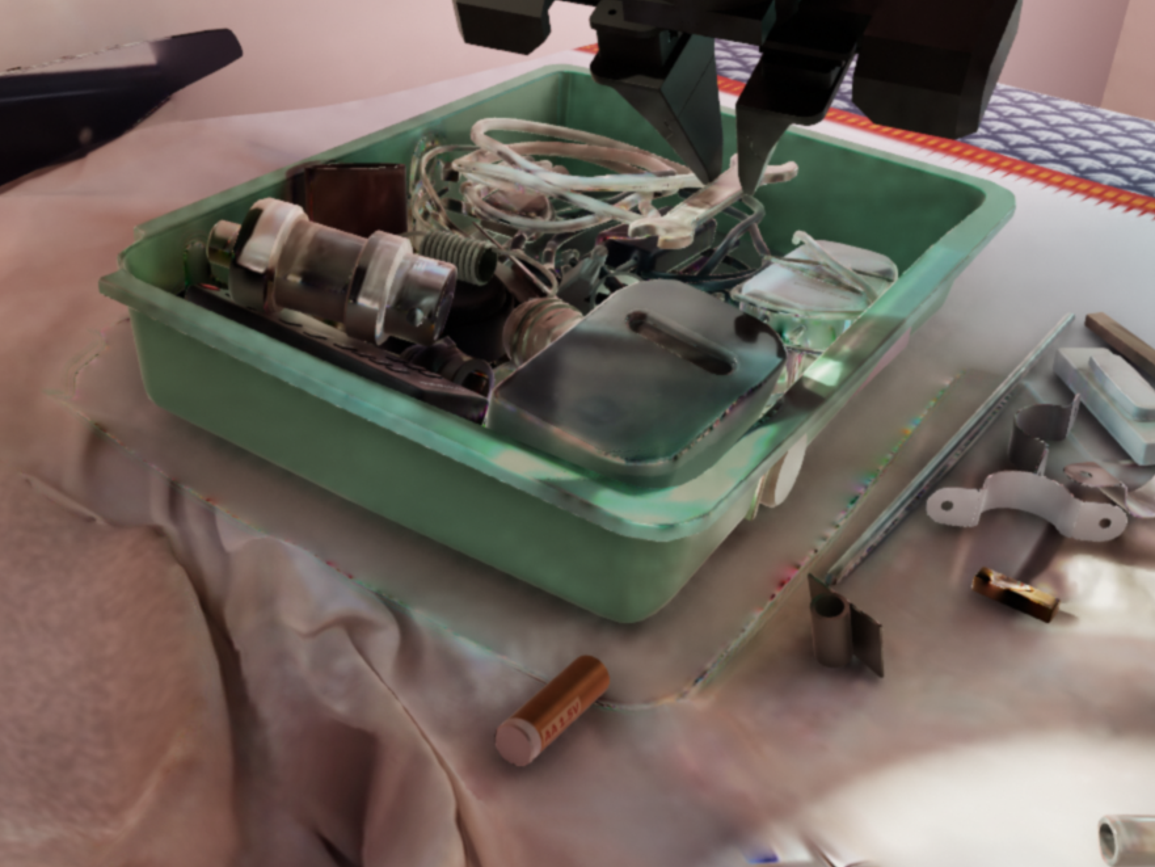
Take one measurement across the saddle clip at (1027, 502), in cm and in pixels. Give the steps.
Physical size ≈ 7.5 cm
Edges: (933, 492), (1124, 513)
Apparent size = sqrt((1124 - 933)^2 + (513 - 492)^2) = 192 px
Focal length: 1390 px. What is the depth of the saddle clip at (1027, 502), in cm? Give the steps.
Distance = focal length * physical size / apparent size = 1390 * 7.5 / 192 = 54.3 cm
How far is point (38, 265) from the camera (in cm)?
65.8
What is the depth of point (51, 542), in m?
0.49
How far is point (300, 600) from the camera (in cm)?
47.4
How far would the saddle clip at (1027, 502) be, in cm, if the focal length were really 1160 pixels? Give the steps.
Distance = focal length * physical size / apparent size = 1160 * 7.5 / 192 = 45.3 cm
